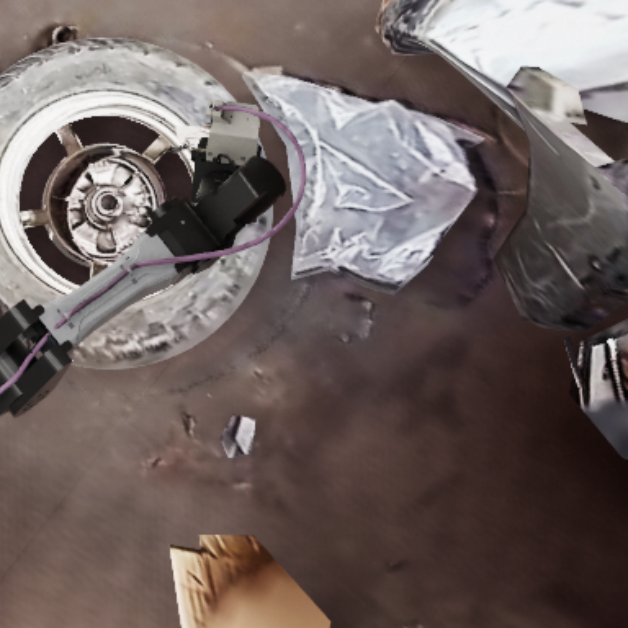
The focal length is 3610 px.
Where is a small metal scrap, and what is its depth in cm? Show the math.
Position in the image: (236, 442)
Edges: (234, 457), (239, 415)
Size in the image = sqrt((239 - 234)^2 + (457 - 415)^2) = 42 px
True size: about 5.3 cm
Depth = focal length * true size / size in the image = 3610 * 5.3 / 42 = 455.5 cm
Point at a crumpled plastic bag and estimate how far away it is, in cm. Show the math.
Position in the image: (403, 169)
Edges: (337, 274), (365, 99)
Size in the image = sqrt((365 - 337)^2 + (274 - 99)^2) = 177 px
True size: about 22.9 cm
Depth = focal length * true size / size in the image = 3610 * 22.9 / 177 = 467.1 cm
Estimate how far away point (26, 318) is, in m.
4.07
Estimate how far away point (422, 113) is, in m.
4.54
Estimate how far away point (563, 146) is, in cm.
402.8
